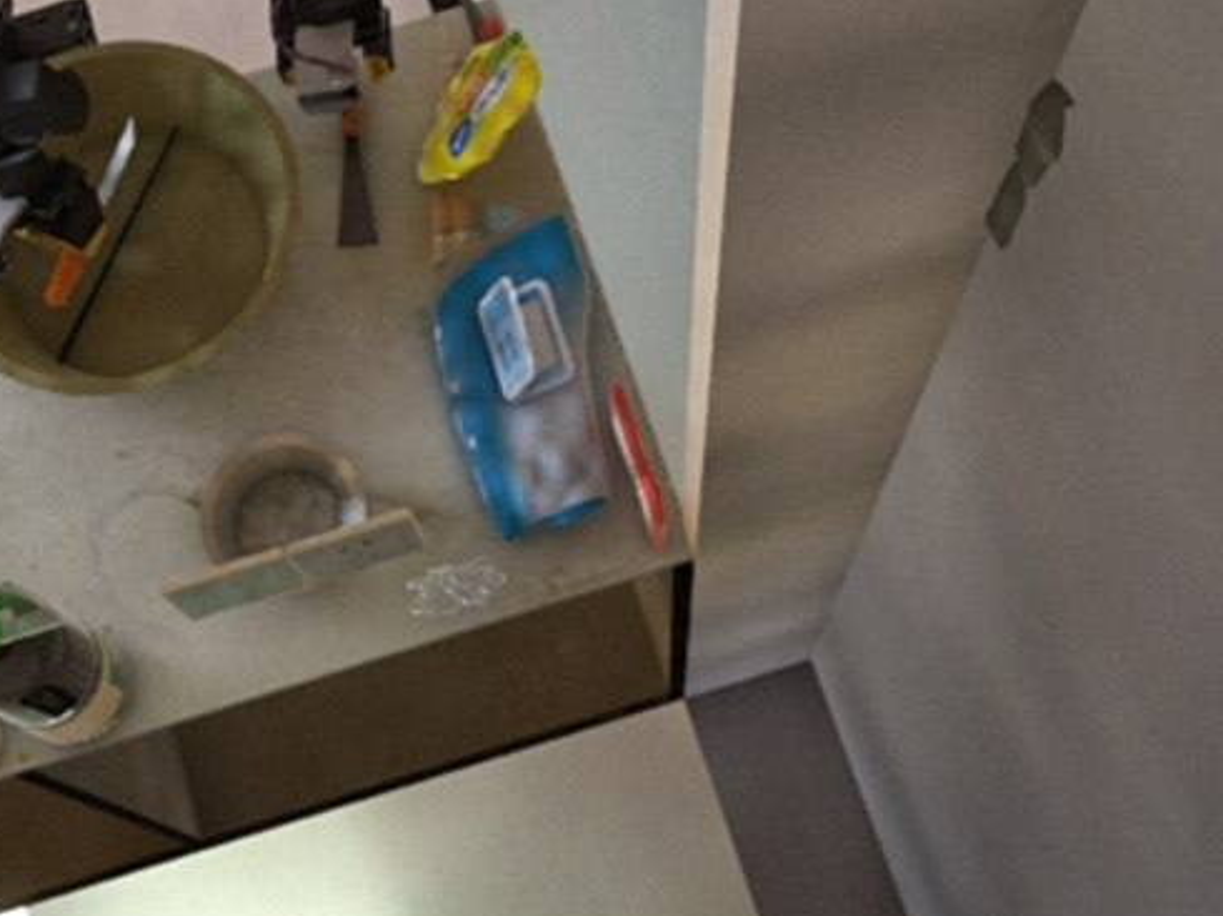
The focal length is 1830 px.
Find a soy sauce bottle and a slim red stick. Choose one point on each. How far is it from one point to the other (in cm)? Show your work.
Soy sauce bottle: pixel (83, 674), depth: about 146.1 cm
Slim red stick: pixel (644, 476), depth: about 151.4 cm
Gap in the image plane: about 47.8 cm
Depth gap = 151.4 - 146.1 = 5.3 cm
Total distance = sqrt(gap in the image plane^2 + depth gap^2) = sqrt(47.8^2 + 5.3^2) = 48.1 cm
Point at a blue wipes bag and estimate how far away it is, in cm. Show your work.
Position in the image: (518, 414)
Opposite edges: (450, 401), (584, 363)
Apparent size = sqrt((584 - 450)^2 + (401 - 363)^2) = 139 px
Actual size: about 12.7 cm
Depth = focal length * actual size / apparent size = 1830 * 12.7 / 139 = 167.2 cm
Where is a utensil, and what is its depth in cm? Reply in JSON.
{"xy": [353, 183], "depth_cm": 174.2}
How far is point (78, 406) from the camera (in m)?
1.695
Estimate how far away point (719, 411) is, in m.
1.212
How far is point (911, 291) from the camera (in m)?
1.103
